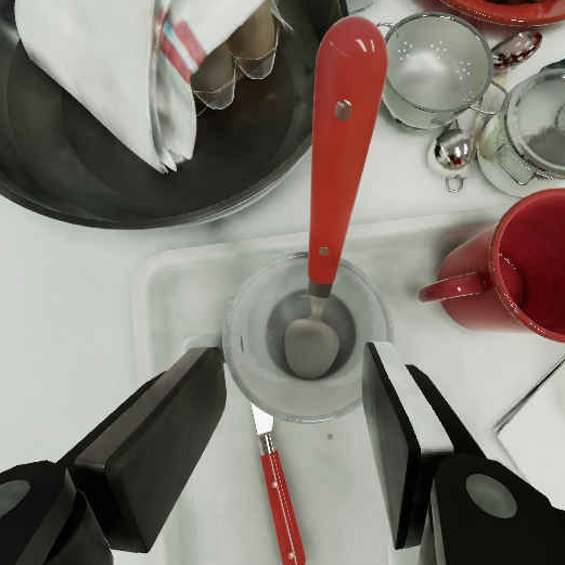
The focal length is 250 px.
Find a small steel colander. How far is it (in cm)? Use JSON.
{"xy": [413, 92], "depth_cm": 24.4}
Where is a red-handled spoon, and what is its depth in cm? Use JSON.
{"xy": [341, 145], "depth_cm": 7.1}
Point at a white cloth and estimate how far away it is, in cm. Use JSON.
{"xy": [137, 38], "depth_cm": 16.9}
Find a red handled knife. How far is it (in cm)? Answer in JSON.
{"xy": [281, 516], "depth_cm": 18.8}
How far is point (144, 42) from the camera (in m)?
0.166
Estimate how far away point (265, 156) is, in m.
0.235
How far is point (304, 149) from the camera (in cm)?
17.7
